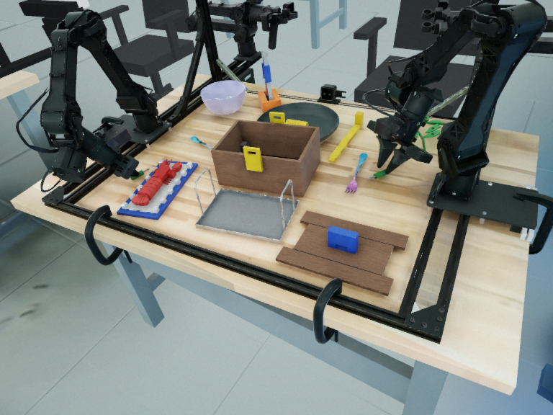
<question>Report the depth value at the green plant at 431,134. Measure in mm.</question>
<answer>1071</answer>
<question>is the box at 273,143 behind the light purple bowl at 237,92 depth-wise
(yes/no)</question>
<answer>No</answer>
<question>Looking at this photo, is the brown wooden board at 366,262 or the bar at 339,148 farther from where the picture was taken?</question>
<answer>bar</answer>
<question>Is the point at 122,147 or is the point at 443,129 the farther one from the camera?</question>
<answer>point at 122,147</answer>
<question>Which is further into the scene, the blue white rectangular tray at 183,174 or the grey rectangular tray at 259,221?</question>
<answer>blue white rectangular tray</answer>
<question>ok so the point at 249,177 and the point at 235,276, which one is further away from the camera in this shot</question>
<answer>point at 249,177</answer>
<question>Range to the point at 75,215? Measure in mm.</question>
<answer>1012</answer>
